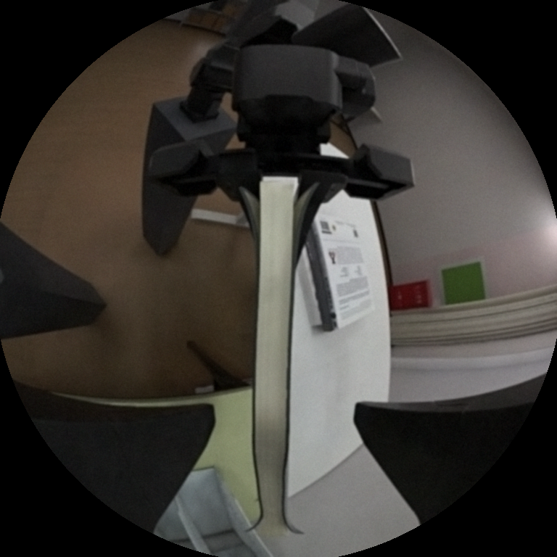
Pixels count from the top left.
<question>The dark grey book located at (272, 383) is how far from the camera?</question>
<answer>~0.066m</answer>
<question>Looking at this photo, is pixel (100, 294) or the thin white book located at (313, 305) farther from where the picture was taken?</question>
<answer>pixel (100, 294)</answer>
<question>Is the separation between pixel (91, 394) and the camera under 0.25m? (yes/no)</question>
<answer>no</answer>
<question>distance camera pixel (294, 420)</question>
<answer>~0.346m</answer>
